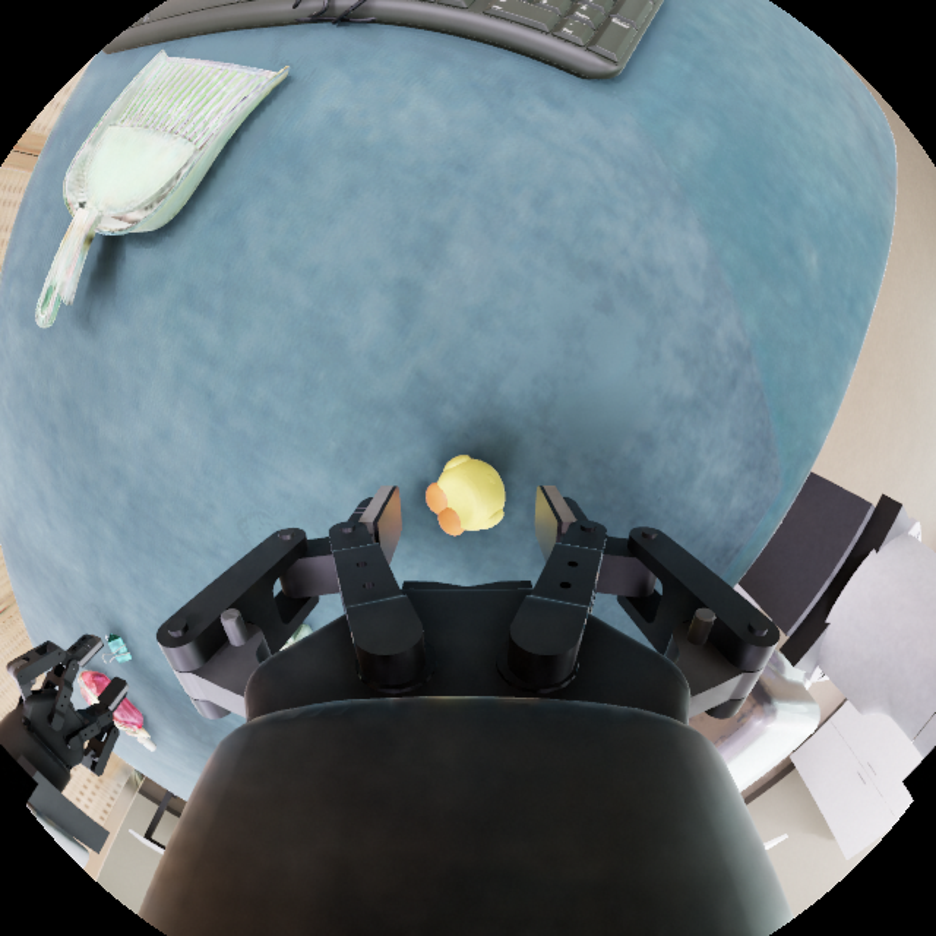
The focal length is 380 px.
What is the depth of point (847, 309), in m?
0.150
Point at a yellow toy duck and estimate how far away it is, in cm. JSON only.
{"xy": [468, 505], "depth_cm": 16.1}
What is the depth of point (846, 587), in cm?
19.5
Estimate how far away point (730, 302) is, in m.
0.156
